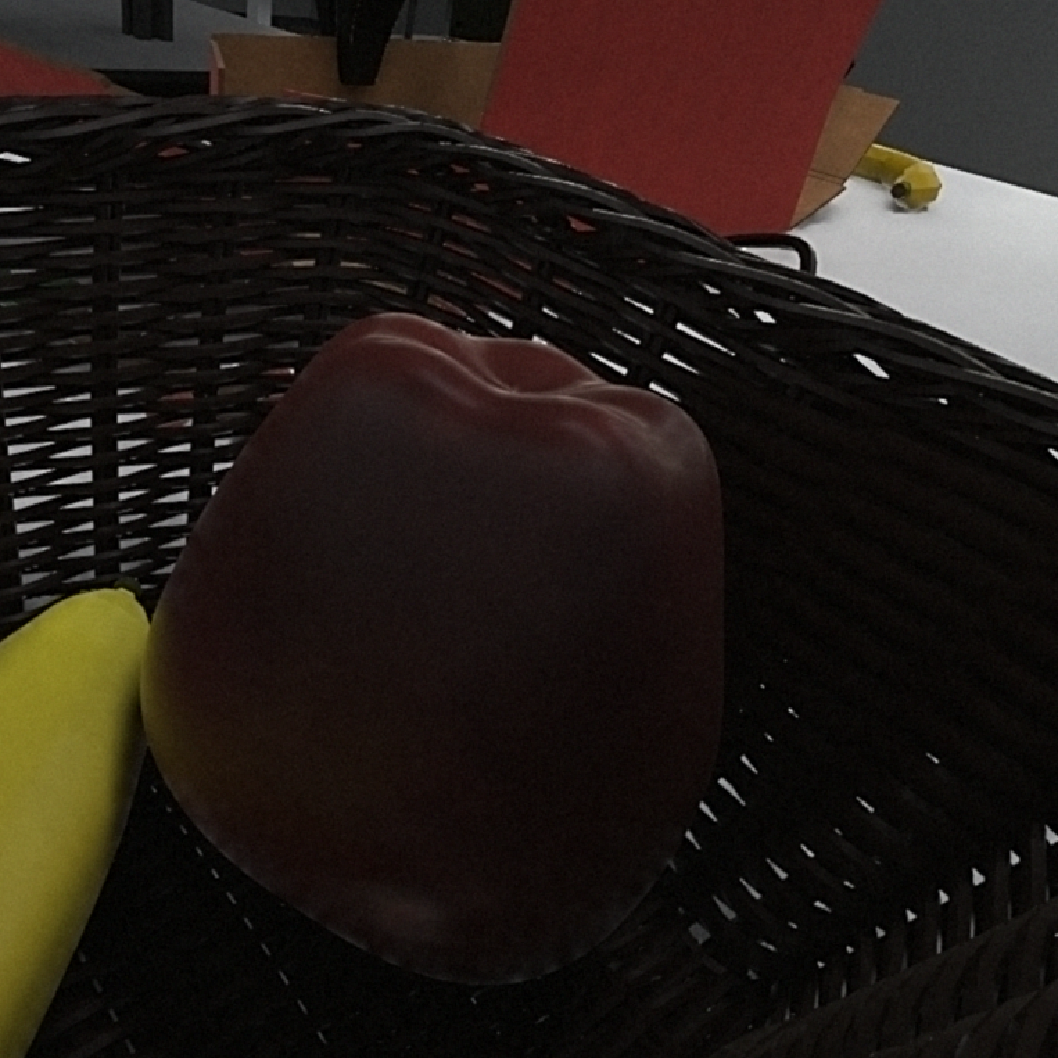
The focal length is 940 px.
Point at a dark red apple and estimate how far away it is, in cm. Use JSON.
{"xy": [423, 606], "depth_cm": 9.7}
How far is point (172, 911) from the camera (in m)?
0.134
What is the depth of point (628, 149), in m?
0.404
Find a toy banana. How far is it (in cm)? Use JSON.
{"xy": [906, 187], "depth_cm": 67.6}
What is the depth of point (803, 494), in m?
0.141
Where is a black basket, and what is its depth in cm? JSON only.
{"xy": [1044, 677], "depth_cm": 11.5}
